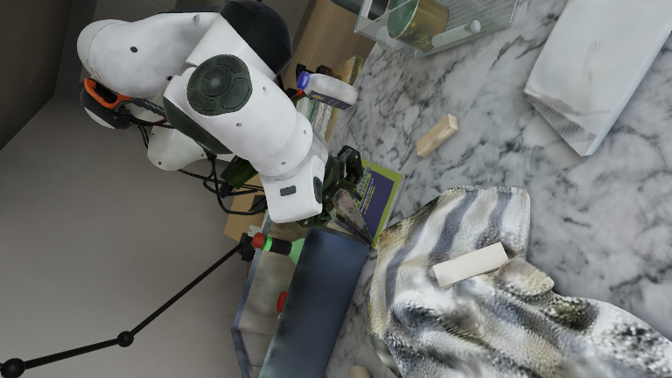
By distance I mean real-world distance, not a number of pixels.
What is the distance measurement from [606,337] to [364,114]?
699 millimetres

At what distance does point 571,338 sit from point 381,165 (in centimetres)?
50.9

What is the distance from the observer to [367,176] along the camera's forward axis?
2.795 ft

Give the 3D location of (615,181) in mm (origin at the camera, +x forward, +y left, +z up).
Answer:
(406, -251, 7)

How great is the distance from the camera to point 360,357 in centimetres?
70.4

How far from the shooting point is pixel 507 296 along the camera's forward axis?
17.26 inches

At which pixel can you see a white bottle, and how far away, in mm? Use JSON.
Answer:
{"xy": [321, 91], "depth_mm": 999}

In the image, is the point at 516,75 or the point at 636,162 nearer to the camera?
the point at 636,162

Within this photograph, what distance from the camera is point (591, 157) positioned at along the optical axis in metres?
0.436

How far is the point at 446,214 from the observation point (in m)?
0.551

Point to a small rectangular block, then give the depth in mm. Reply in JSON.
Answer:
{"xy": [476, 260], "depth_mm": 479}

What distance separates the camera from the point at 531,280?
434 millimetres

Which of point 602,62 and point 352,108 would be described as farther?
point 352,108

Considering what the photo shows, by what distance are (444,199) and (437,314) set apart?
0.523 feet

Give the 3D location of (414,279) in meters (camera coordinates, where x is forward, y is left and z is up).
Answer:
(0.512, -0.088, -0.102)

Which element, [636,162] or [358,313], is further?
[358,313]

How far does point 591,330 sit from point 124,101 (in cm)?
66.9

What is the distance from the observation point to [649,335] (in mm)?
334

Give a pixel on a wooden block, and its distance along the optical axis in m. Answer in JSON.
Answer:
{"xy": [442, 134], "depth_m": 0.655}

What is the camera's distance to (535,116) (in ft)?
1.696
